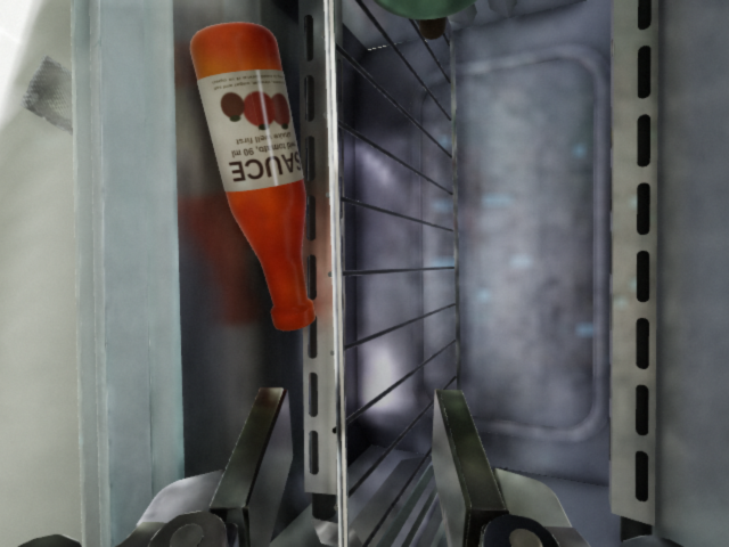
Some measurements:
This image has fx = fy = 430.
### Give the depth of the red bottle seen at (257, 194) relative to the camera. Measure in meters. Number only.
0.148

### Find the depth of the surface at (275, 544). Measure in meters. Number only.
0.172

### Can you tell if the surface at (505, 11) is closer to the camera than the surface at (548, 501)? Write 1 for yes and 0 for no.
0

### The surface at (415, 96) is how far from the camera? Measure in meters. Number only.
0.244

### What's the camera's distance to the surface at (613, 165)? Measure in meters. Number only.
0.163

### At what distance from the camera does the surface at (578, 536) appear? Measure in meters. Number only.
0.071

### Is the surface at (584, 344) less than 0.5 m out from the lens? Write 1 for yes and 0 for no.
1

